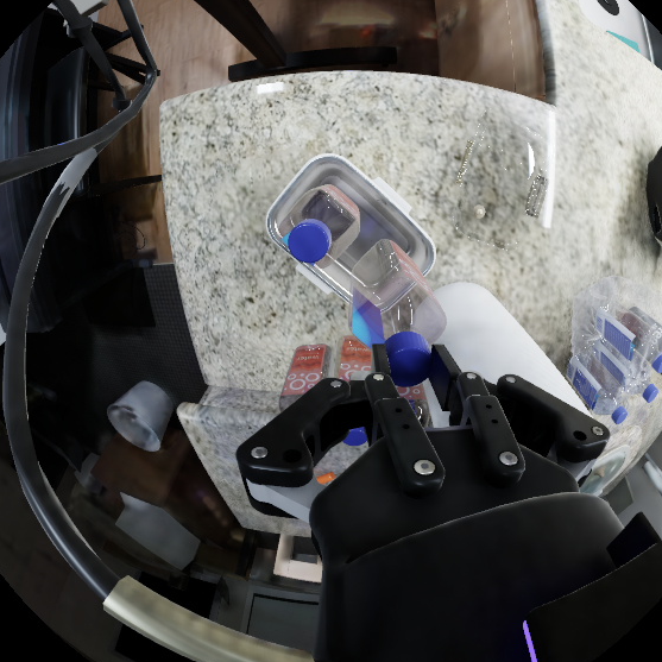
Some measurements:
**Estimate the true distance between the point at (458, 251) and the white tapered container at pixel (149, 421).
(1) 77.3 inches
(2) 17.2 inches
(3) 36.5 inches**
1

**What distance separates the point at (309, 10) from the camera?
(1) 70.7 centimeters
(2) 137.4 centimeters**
1

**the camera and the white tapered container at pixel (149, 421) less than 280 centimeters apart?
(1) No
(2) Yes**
2

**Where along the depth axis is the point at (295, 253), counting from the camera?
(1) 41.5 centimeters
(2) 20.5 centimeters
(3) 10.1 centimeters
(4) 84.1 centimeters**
2

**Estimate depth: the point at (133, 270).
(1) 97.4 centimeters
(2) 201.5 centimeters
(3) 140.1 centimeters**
3

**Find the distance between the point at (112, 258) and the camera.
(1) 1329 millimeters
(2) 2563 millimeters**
1

